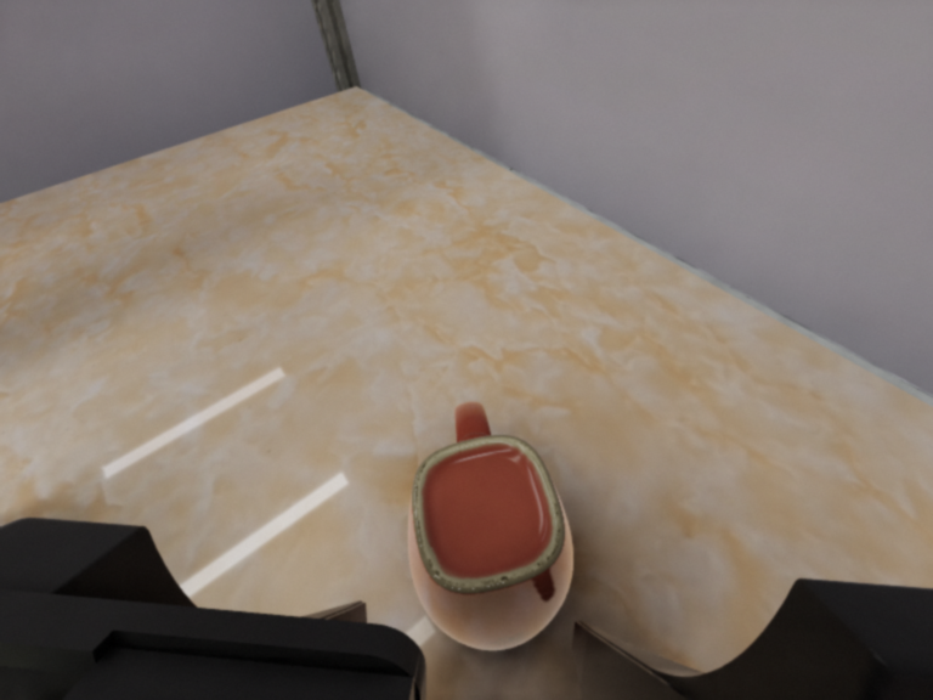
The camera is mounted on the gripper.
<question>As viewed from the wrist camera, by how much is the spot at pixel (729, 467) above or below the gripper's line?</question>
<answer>The spot at pixel (729, 467) is 17 millimetres up.</answer>
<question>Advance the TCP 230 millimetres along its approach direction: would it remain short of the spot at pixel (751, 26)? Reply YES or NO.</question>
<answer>NO</answer>
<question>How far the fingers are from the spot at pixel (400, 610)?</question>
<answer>approx 53 millimetres</answer>
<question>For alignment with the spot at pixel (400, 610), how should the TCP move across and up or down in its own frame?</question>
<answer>The sideways and vertical offset from the gripper's axis to the spot at pixel (400, 610) is 33 millimetres left and 30 millimetres down.</answer>
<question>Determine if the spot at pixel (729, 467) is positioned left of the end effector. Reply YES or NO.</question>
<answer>NO</answer>
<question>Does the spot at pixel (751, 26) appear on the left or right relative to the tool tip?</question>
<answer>That's right.</answer>
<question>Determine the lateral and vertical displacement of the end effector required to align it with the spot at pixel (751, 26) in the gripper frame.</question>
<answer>It's 147 millimetres right and 247 millimetres up in the gripper's frame.</answer>
